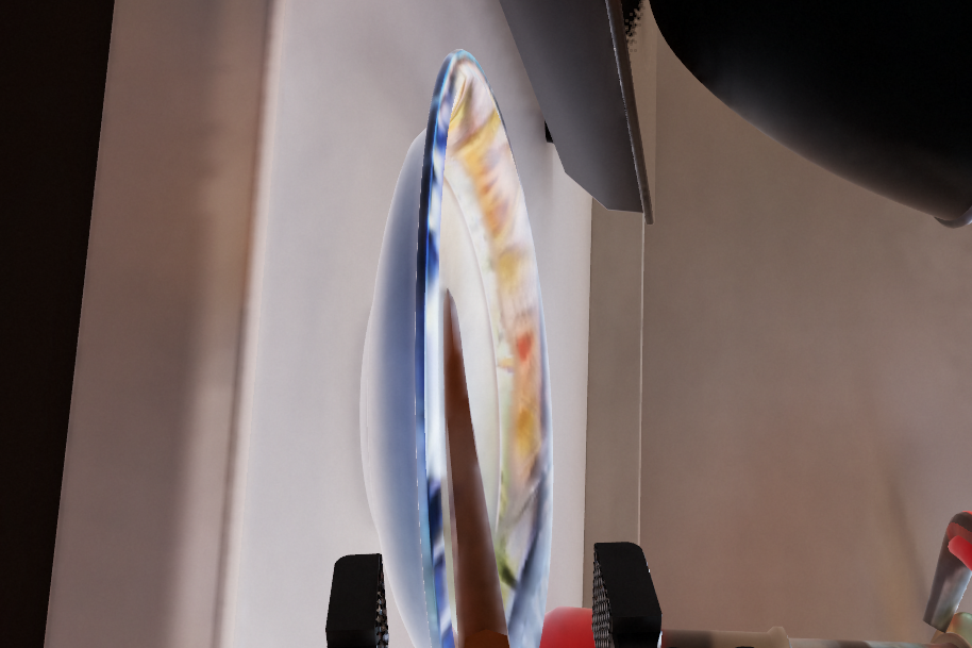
**left or right to line up w/ the spot at pixel (27,46)?**
Left.

**How far is the spot at pixel (433,464) displaced sideways from the gripper fingers?**
Left 0.009 m.

**Would the hand remain short of the spot at pixel (484,412) following a 0.089 m forward move along its axis? Answer yes or no.**
Yes.

**how far is the spot at pixel (27,46) off the gripper line vertically in the hand cam**
Up 0.068 m.

